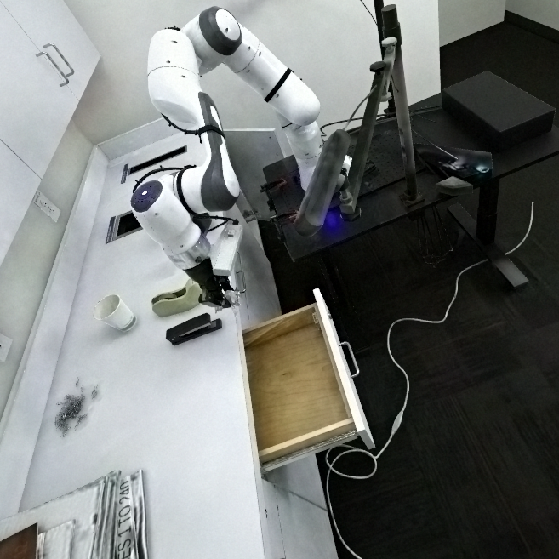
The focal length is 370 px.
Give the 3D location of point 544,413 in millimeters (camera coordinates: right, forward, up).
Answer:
(1028, 1415, -508)

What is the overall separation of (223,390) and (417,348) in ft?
3.558

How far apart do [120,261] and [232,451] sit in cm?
88.4

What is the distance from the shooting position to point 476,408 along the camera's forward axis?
151.0 cm

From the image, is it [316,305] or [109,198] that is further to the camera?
[109,198]

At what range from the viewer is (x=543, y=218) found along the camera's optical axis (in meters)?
1.870

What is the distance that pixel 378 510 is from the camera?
1454mm

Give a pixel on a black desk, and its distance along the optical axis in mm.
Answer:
(388, 171), 1307 mm

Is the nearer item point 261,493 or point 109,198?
point 261,493

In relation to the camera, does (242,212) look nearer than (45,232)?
No

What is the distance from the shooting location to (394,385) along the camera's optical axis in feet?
5.517

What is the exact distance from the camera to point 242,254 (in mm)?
1624

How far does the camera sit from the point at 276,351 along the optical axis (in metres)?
1.184

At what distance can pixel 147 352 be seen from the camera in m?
1.153

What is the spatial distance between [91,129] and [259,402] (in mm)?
1651

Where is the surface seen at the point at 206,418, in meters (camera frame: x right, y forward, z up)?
(-0.172, 0.964, -0.329)

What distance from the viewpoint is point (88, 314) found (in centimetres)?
134.5

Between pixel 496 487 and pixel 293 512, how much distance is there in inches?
31.25

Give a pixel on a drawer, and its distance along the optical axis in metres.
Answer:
(301, 407), 1.056 metres
